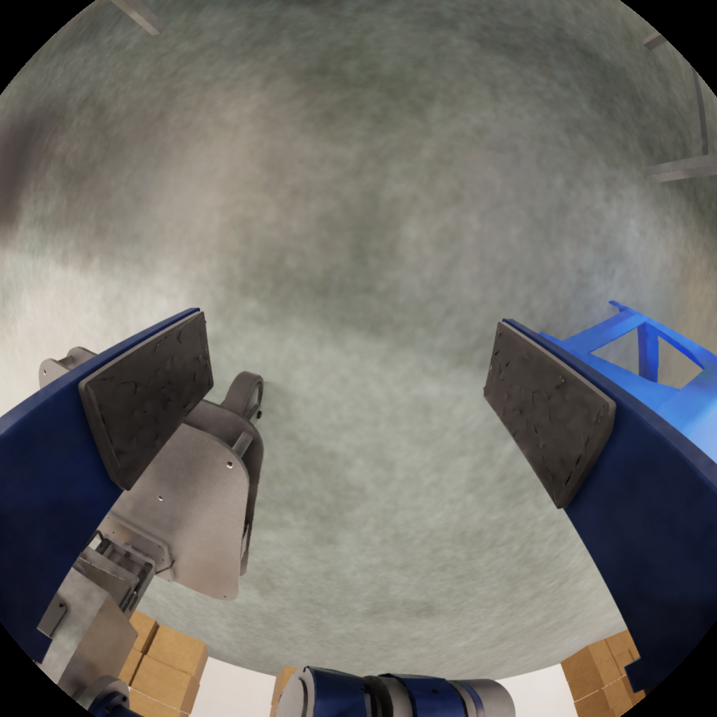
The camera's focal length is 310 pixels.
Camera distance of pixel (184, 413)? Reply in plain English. Estimated at 7.3 cm.
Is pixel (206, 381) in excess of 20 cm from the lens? no
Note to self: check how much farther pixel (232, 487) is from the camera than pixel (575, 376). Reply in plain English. Roughly 37.2 cm.
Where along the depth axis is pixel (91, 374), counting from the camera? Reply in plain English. It's 4.1 cm away.
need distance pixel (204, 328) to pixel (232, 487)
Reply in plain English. Around 42.3 cm, point to point.
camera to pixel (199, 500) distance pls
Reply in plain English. Around 43.5 cm.
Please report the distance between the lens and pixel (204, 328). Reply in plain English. That's 8.5 cm.
